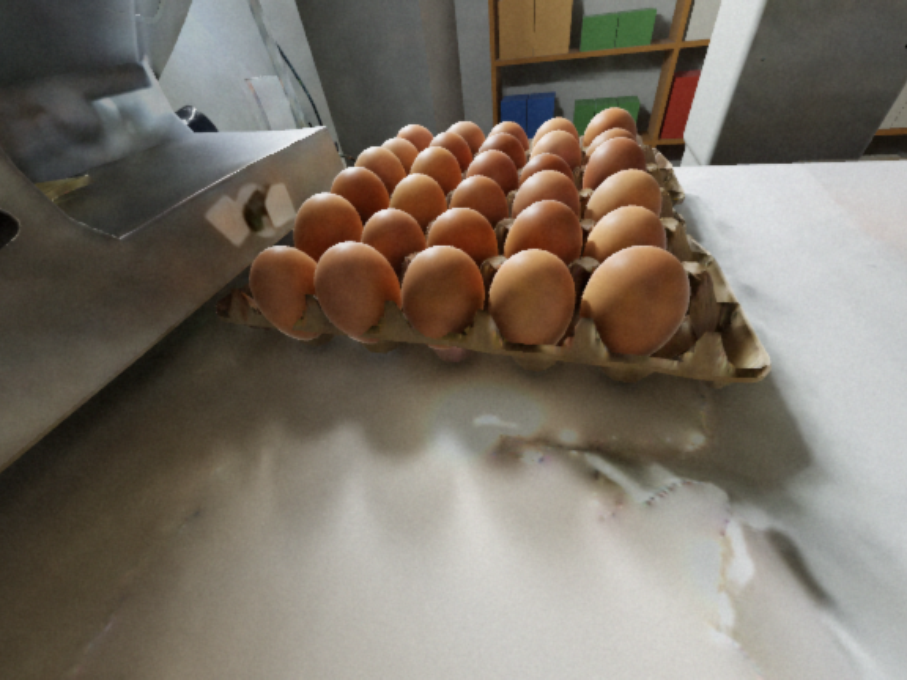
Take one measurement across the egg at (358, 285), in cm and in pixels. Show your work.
Actual span ≈ 4.5 cm
Edge pixels: (332, 324), (381, 254)
Span in the image = sqrt((381 - 332)^2 + (324 - 254)^2) = 85 px
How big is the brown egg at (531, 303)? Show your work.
Actual span ≈ 4.4 cm
Edge pixels: (529, 344), (534, 249)
Span in the image = sqrt((534 - 529)^2 + (344 - 249)^2) = 95 px
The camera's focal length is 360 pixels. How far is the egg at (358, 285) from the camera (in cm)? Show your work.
Distance from the camera = focal length * actual span / span in the image = 360 * 4.5 / 85 = 19.1 cm
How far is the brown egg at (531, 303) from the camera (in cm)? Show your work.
Distance from the camera = focal length * actual span / span in the image = 360 * 4.4 / 95 = 16.7 cm
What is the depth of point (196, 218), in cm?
22.9
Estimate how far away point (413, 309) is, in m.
0.175
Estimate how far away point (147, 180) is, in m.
0.279
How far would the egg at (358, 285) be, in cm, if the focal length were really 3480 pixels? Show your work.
Distance from the camera = focal length * actual span / span in the image = 3480 * 4.5 / 85 = 184.2 cm
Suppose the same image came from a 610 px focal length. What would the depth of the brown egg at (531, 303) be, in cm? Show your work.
Distance from the camera = focal length * actual span / span in the image = 610 * 4.4 / 95 = 28.3 cm
